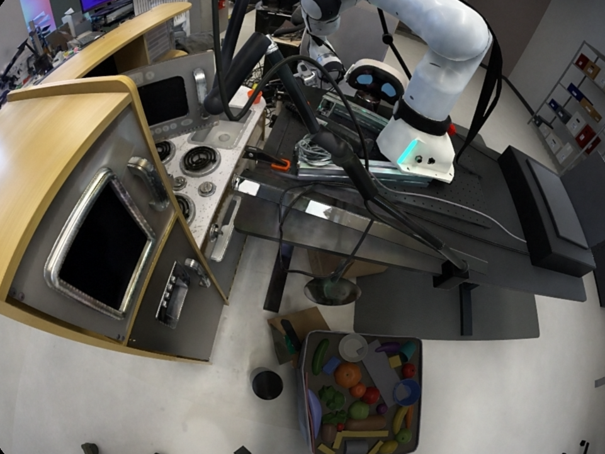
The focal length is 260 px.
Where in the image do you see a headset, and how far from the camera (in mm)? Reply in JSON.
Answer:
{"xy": [383, 88], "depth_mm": 696}

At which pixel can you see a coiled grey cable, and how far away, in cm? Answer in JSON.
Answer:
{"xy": [326, 156], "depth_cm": 52.0}

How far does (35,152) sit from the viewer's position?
0.17 m

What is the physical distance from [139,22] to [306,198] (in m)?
0.66

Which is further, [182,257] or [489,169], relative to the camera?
[489,169]

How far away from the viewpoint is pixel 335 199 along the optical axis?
55.7 centimetres

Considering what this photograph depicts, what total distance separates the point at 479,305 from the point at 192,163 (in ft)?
5.17

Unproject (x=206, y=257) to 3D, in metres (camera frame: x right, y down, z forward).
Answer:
(-0.266, 0.083, 0.686)

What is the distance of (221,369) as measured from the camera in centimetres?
94.1

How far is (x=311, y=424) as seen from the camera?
25.45 inches

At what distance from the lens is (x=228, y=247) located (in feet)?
3.10

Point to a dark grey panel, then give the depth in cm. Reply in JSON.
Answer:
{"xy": [575, 206], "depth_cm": 59.3}

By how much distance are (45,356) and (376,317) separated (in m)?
1.73

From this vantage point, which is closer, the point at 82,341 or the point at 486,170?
the point at 82,341

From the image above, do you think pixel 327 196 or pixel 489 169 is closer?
pixel 327 196

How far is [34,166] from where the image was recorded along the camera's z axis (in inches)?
6.51

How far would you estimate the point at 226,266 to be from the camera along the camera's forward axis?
97.1cm

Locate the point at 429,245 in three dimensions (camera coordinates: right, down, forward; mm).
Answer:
(203, 30, 383)

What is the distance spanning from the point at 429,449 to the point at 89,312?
1.39m

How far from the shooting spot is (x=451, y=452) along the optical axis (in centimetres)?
79.2
